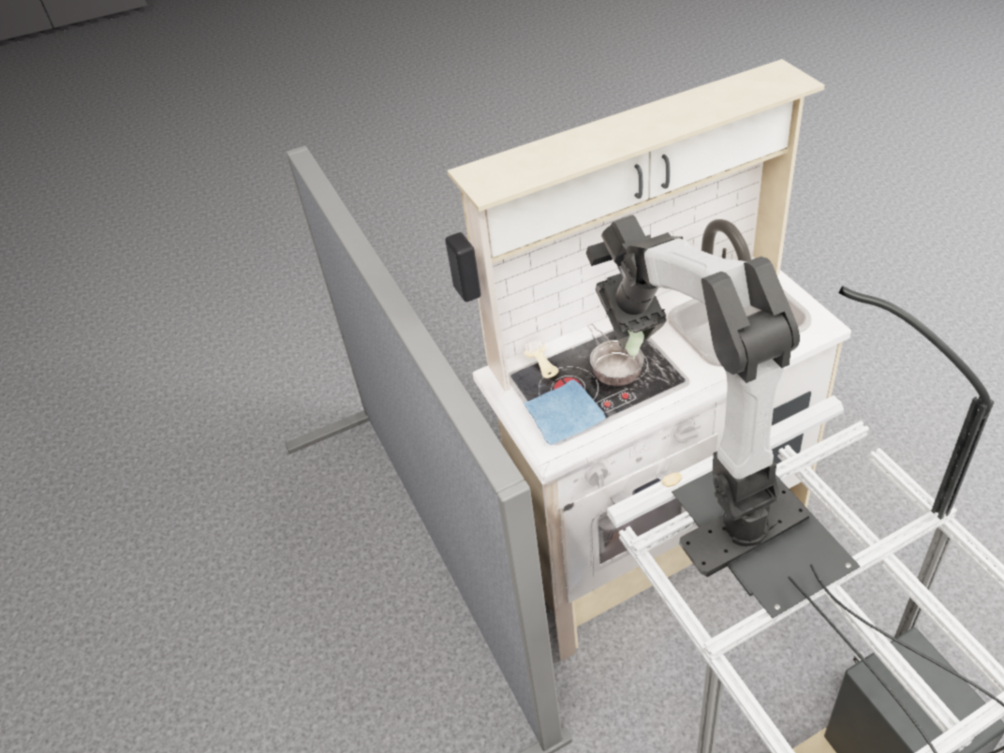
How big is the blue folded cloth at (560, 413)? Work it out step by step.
Physical span ≈ 10.9 cm
Endpoints: (537, 425), (591, 398)
Apparent span = √((591 - 537)² + (425 - 398)²) = 60 px
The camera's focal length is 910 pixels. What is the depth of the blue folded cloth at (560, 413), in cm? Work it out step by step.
Distance = focal length · physical span / apparent span = 910 · 10.9 / 60 = 165.3 cm
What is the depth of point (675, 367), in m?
1.65
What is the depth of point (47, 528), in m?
2.24
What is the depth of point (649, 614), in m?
2.00
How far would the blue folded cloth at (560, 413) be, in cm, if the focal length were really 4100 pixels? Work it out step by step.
Distance = focal length · physical span / apparent span = 4100 · 10.9 / 60 = 744.8 cm
